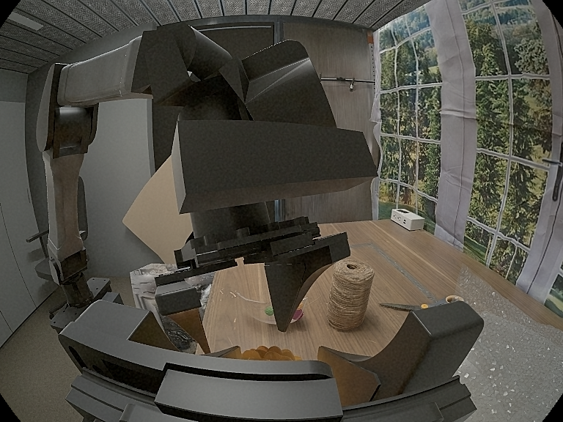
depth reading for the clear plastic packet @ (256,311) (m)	0.35
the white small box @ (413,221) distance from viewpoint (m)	0.75
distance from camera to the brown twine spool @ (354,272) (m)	0.33
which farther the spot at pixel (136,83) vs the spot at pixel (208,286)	spot at pixel (208,286)
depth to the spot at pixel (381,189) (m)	1.07
